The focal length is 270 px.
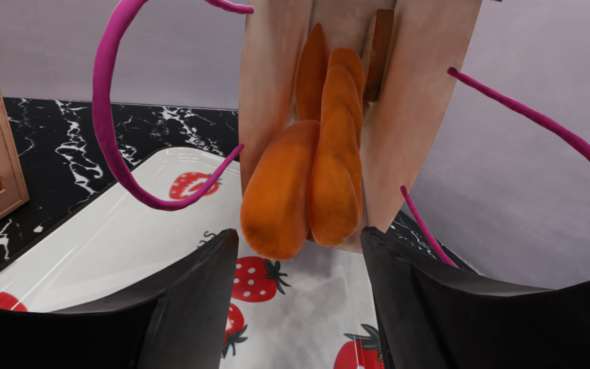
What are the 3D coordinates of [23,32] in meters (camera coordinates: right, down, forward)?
(-0.346, -0.194, 0.350)

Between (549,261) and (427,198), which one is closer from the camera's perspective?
(549,261)

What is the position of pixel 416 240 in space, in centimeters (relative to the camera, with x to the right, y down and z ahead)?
(16.3, 7.4, 36.8)

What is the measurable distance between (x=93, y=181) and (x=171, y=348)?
26.9cm

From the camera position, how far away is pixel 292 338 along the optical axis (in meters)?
0.202

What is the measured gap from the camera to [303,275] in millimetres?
254

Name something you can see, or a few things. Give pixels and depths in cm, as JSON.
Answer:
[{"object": "braided long bread", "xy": [340, 88], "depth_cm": 25.2}, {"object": "bread slice", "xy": [373, 68], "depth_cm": 33.4}]

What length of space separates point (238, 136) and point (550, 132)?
413mm

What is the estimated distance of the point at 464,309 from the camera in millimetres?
63

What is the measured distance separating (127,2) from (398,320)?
5.05 inches

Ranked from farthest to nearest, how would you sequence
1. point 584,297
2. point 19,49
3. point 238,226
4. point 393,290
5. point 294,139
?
point 19,49, point 238,226, point 294,139, point 393,290, point 584,297

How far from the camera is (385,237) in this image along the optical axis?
0.394 ft

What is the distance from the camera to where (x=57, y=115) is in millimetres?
353

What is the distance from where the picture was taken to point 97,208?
0.778 ft

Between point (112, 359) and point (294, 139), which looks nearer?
point (112, 359)

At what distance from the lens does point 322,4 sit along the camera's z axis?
0.366 meters

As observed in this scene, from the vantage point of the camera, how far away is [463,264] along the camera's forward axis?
1.162 feet
